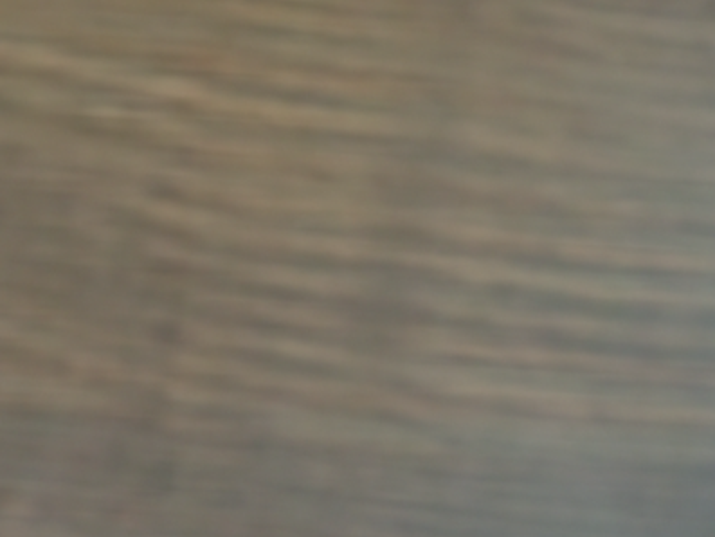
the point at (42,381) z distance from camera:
214mm
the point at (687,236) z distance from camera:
217mm
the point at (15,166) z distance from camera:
209mm
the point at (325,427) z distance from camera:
217mm
